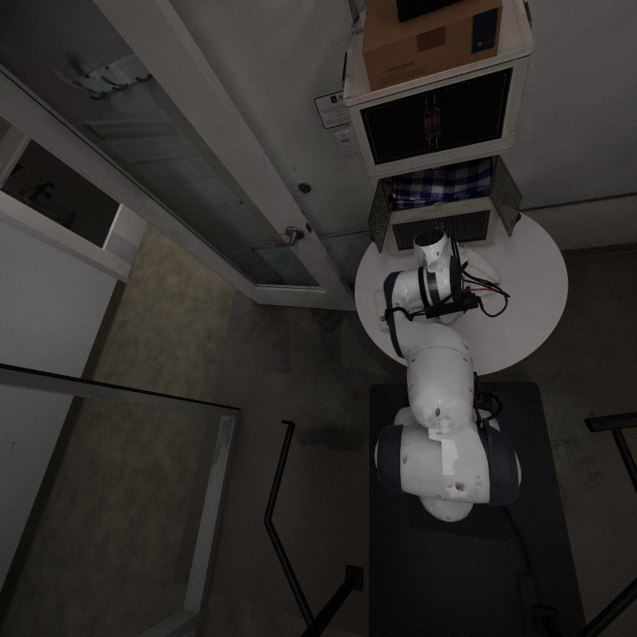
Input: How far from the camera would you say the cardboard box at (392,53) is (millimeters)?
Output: 739
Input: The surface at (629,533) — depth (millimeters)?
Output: 1380
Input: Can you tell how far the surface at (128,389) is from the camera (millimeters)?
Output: 1617
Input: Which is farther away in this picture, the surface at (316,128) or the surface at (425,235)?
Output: surface at (316,128)
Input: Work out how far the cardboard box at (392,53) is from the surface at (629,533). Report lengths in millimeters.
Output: 2199
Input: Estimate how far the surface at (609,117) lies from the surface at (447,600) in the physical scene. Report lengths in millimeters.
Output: 1776
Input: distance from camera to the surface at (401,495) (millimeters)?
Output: 1113
